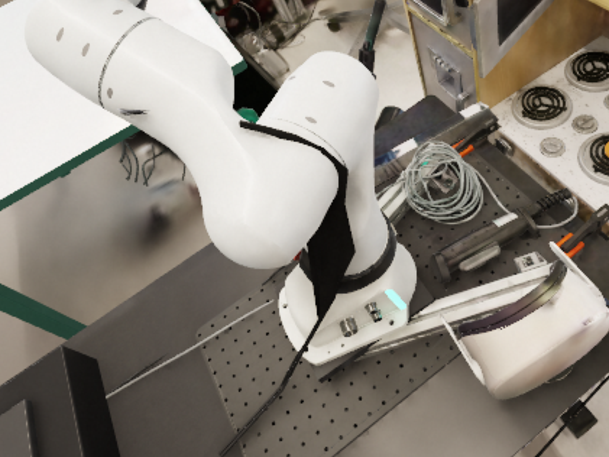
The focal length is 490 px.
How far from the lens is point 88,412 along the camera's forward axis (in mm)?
872

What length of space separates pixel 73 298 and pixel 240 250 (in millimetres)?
1763

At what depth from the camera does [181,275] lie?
1.010 meters

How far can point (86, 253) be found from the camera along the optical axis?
83.61 inches

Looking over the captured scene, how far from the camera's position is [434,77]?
122.8 cm

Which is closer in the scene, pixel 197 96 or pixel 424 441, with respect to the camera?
pixel 197 96

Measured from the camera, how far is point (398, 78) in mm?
2016

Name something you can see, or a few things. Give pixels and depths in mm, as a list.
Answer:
- coiled grey cable [423,155]: 861 mm
- headset [564,331]: 563 mm
- microwave door [499,13]: 776 mm

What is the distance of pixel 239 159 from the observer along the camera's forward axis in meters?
0.456

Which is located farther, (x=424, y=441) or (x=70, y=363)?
(x=70, y=363)

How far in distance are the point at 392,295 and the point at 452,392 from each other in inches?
6.85

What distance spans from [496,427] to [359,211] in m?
0.370

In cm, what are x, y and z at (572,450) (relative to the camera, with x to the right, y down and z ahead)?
(66.5, 52.5, 123.1)

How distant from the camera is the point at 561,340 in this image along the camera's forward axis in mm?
562

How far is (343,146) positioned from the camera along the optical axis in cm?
48.7

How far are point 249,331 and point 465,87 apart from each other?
721mm

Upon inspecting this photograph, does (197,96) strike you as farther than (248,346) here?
No

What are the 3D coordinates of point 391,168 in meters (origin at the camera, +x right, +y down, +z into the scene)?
(0.177, -0.129, 0.949)
